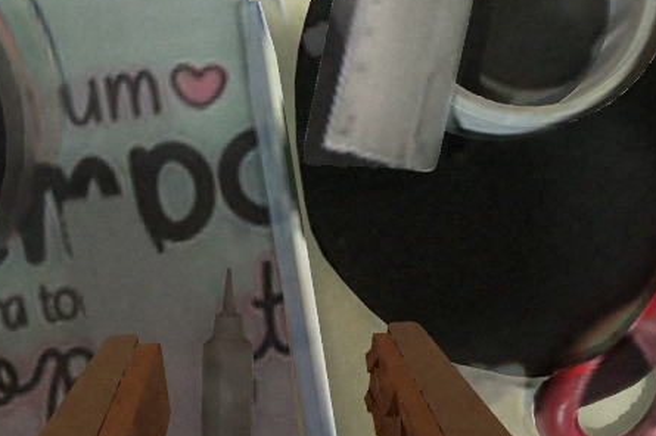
How far ahead of the fingertips is the silver ruler seen at (x=373, y=9), measured along the gripper's pointing direction?
Options: 3.0 cm | 4.4 cm | 6.3 cm | 9.1 cm
-> 9.1 cm
Is the arm lined up on the silver ruler seen at (x=373, y=9), give or take 3 cm?
Options: Yes | No
-> No
How far must the jaws travel forward to reach the level of the tape roll?
Options: 16.7 cm | 9.6 cm
-> 9.6 cm
